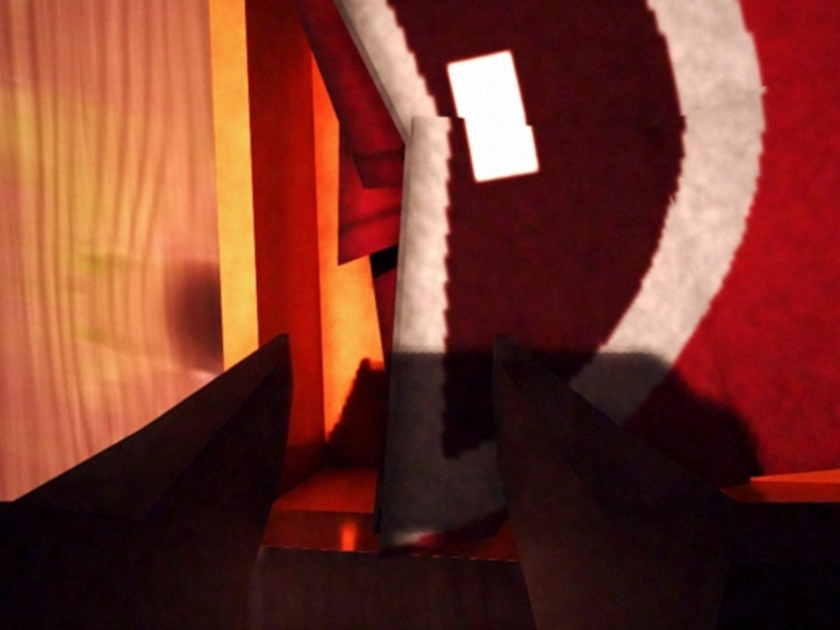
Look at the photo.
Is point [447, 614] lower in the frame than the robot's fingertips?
yes
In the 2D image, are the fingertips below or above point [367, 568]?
above
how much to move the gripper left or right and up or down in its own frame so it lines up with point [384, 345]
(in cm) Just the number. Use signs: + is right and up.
[-0.3, -2.0]
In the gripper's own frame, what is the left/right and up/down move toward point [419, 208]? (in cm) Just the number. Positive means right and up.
[0.5, 1.9]
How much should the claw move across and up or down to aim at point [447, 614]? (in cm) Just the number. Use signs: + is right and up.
[1.1, -8.5]
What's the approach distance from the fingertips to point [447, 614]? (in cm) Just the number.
2.4
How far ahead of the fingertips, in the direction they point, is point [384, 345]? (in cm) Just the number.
4.2
